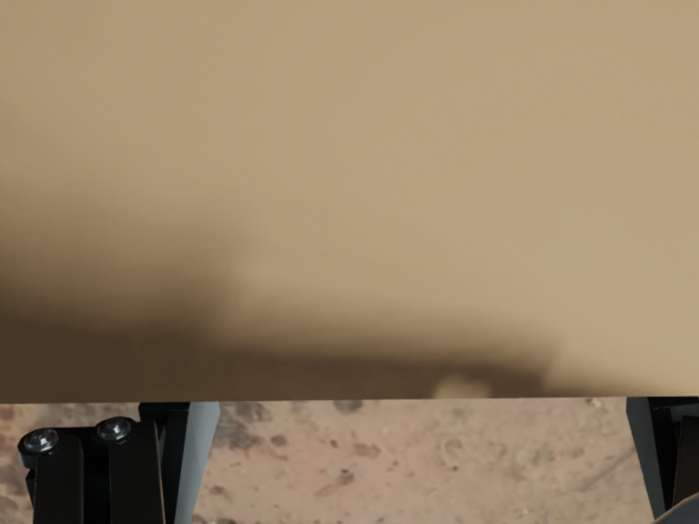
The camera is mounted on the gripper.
**Question:** How should I move — left/right, up/down — so the gripper aims at the spot at pixel (450, 431)?
(a) right: 0.01 metres, up: 0.09 metres
(b) right: 0.01 metres, down: 0.09 metres
**Answer:** b

**Question:** How should I move — left/right, up/down — so the gripper aims at the spot at pixel (0, 489)?
(a) left: 0.13 metres, up: 0.12 metres
(b) right: 0.13 metres, up: 0.12 metres
(c) left: 0.13 metres, down: 0.12 metres
(d) right: 0.13 metres, down: 0.12 metres
**Answer:** c

**Question:** How should I move — left/right, up/down — so the gripper aims at the spot at pixel (584, 402)?
(a) right: 0.05 metres, down: 0.08 metres
(b) left: 0.05 metres, down: 0.08 metres
(c) right: 0.05 metres, up: 0.08 metres
(d) left: 0.05 metres, up: 0.08 metres
**Answer:** a

**Question:** find the forward offset of the spot at pixel (584, 402) from the fingertips along the approach axis
(a) 0.10 metres
(b) 0.03 metres
(c) 0.04 metres
(d) 0.07 metres
**Answer:** a

**Question:** The spot at pixel (0, 489) is how far from the camera?
(a) 0.34 metres
(b) 0.70 metres
(c) 0.17 metres
**Answer:** a

**Question:** Please estimate how far the spot at pixel (450, 431) lies ahead of the gripper tips along its pointing axis.
(a) 0.11 metres
(b) 0.05 metres
(c) 0.02 metres
(d) 0.01 metres
**Answer:** a

